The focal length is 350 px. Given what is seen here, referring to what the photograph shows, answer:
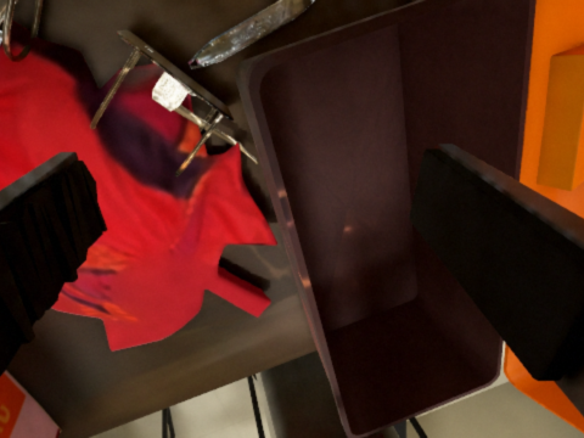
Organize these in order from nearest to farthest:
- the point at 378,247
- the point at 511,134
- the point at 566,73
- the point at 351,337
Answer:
the point at 566,73 → the point at 511,134 → the point at 378,247 → the point at 351,337

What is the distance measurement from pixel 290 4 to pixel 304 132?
10.4 cm

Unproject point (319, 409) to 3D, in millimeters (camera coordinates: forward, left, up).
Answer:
(484, -35, -256)

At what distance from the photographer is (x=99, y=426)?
17.24 inches

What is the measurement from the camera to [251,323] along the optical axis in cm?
43.0

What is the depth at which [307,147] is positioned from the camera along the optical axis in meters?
0.344

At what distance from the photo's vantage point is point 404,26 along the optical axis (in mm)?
310

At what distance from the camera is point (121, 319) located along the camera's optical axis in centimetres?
34.2

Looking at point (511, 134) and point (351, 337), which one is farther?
point (351, 337)

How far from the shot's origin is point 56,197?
65mm

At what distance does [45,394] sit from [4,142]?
1.026 feet

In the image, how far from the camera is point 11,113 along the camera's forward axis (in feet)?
0.796

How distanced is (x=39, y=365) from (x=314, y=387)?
35.3 centimetres

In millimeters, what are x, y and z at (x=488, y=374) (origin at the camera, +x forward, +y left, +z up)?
(386, -198, -158)

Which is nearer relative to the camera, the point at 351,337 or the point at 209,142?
the point at 209,142

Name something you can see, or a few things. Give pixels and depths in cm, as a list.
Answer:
- metal clip (168, 94): 25.9 cm

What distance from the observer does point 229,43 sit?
283 mm

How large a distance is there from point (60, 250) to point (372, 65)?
12.64 inches
